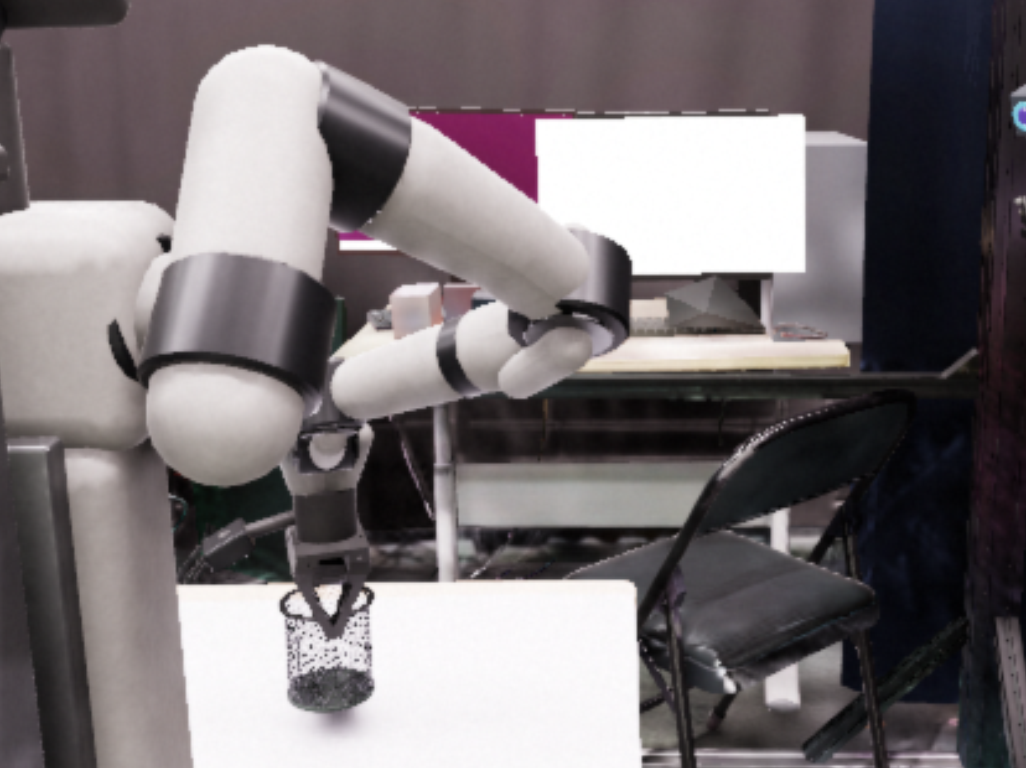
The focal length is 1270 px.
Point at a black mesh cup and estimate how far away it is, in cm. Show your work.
Pixel: (301, 692)
Edges: (285, 651), (371, 648)
Span in pixels = sqrt((371 - 285)^2 + (651 - 648)^2) = 86 px
Real span: about 8.0 cm
Distance from the camera = focal length * real span / span in pixels = 1270 * 8.0 / 86 = 118.1 cm
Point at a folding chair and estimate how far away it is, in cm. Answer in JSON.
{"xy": [747, 593], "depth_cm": 205.8}
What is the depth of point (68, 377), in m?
0.672
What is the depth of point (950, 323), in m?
2.272
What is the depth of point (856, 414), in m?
1.919
